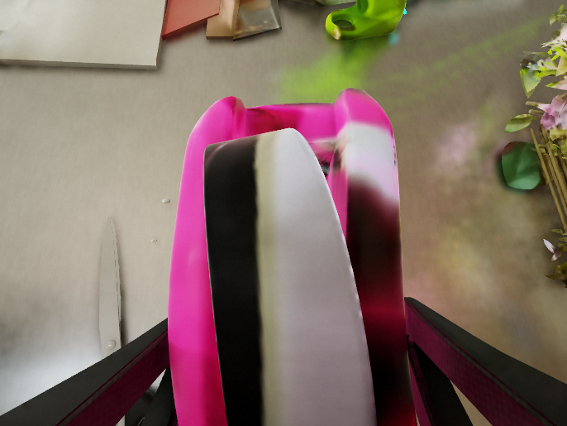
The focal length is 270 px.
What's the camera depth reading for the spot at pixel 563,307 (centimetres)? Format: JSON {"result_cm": 22.5}
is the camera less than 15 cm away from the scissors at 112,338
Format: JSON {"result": false}
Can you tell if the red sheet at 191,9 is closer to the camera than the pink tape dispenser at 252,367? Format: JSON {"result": false}
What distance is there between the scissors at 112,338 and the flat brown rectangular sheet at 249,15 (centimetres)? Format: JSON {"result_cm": 37.8}
